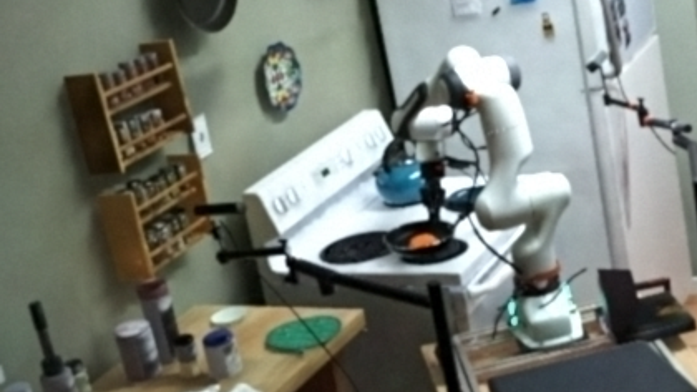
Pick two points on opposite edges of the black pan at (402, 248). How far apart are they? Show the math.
Real size ≈ 19.5 cm
Opposite edges: (386, 244), (454, 231)
Size in pixels = sqrt((454 - 386)^2 + (244 - 231)^2) = 69 px
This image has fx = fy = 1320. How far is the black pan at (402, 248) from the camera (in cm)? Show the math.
Distance = focal length * real size / size in pixels = 1320 * 19.5 / 69 = 373.0 cm
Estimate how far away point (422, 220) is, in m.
3.805
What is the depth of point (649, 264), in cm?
457.1
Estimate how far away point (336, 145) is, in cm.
406.5
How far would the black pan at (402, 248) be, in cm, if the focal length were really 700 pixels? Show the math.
Distance = focal length * real size / size in pixels = 700 * 19.5 / 69 = 197.8 cm
